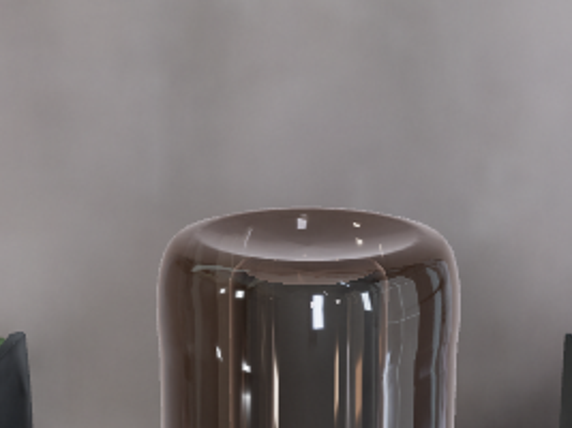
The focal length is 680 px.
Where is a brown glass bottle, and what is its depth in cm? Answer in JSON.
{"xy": [360, 418], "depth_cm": 9.7}
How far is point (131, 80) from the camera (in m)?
0.14
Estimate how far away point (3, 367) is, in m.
0.10
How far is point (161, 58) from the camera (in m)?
0.14
